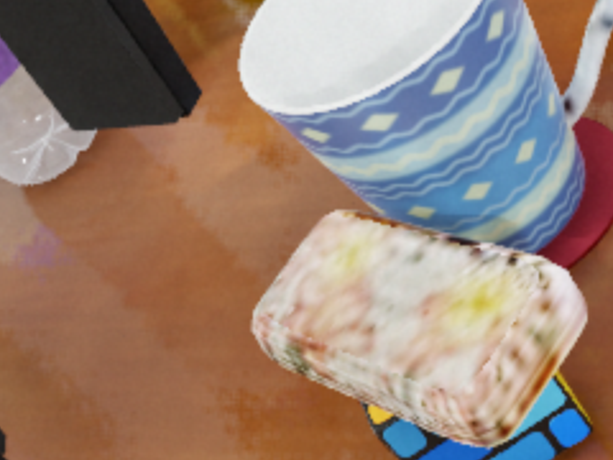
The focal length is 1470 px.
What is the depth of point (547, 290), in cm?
39.8
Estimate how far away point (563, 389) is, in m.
0.437
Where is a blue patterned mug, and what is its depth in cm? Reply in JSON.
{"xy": [422, 116], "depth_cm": 45.0}
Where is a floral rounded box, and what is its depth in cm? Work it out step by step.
Position in the image: (333, 300)
Opposite edges: (380, 408), (455, 235)
Size in the image = √((455 - 380)² + (408 - 235)²) = 189 px
Actual size ≈ 5.6 cm
Depth = focal length × actual size / size in the image = 1470 × 5.6 / 189 = 43.6 cm
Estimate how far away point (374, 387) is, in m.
0.415
